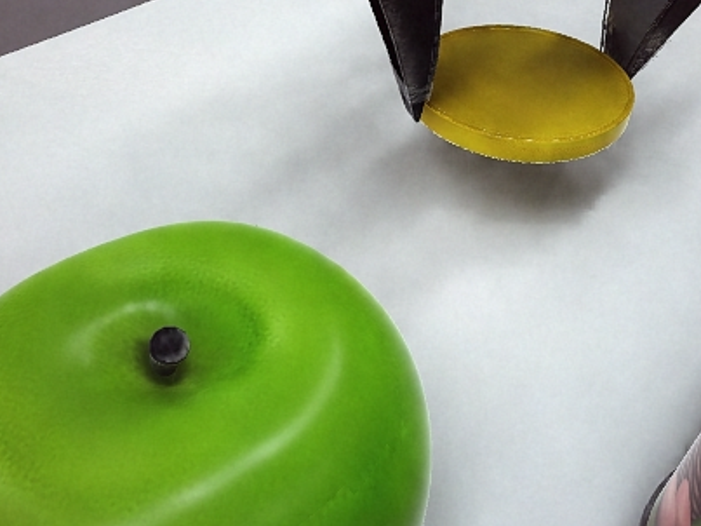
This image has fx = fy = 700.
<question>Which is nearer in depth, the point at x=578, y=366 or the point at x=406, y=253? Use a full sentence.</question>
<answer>For the point at x=578, y=366 versus the point at x=406, y=253, closer to the camera is the point at x=578, y=366.</answer>
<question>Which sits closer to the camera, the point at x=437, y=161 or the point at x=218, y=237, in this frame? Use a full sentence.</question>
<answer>Between the point at x=437, y=161 and the point at x=218, y=237, the one more in the foreground is the point at x=218, y=237.</answer>
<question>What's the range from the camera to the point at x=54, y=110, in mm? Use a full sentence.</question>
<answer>Measured from the camera, the point at x=54, y=110 is 265 mm away.</answer>
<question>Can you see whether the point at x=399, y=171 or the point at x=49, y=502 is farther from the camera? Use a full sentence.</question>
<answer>From the camera's viewpoint, the farther of the point at x=399, y=171 and the point at x=49, y=502 is the point at x=399, y=171.</answer>
